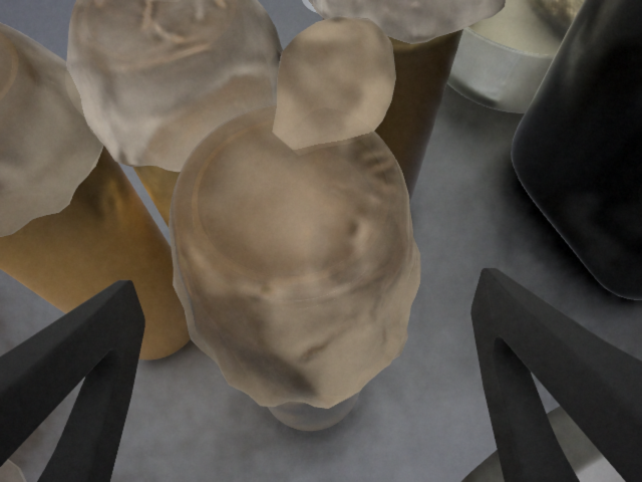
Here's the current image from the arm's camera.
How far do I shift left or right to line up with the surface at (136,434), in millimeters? Approximately 94 mm left.
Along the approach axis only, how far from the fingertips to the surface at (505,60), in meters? Around 0.227 m forward.
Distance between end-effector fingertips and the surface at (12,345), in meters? 0.245 m, roughly.
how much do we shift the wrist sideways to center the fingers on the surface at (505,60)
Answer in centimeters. Approximately 11.8 cm right.
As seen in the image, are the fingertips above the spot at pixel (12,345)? Yes.
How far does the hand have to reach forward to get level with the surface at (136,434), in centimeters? Estimated 5.7 cm.
